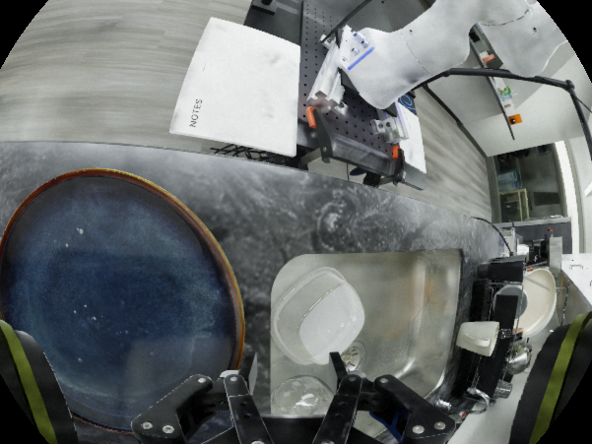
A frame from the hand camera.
- Of the two, the rectangular plastic container at [307, 326] and the dish rack at [489, 367], which one is farther back?
A. the rectangular plastic container
B. the dish rack
- B
- Tell me the distance from the viewpoint to the white mug at [477, 341].
A. 36.6 cm
B. 59.3 cm
- A
- Out of the spot at [107, 76] and the spot at [444, 263], which one is the farther away?
A. the spot at [444, 263]
B. the spot at [107, 76]
- B
- How far away does the spot at [390, 115] sit from the point where this was shot?
A. 46.0 cm
B. 10.3 cm
C. 21.8 cm
- A
- Estimate depth: the spot at [193, 149].
A. 49.4 cm
B. 190.3 cm
C. 96.9 cm
- C
- Tell me the distance from the camera to the spot at [465, 52].
A. 10.1 cm
B. 22.2 cm
C. 4.6 cm
D. 2.1 cm
- B
- For my depth test, please say which of the spot at [428, 333] and the spot at [413, 409] is the farther object.
A. the spot at [413, 409]
B. the spot at [428, 333]
- B
- How far apart, point to point, are the spot at [390, 115] and the rectangular plastic container at [307, 326]?
A. 205.8 cm
B. 47.6 cm
C. 99.0 cm
- B
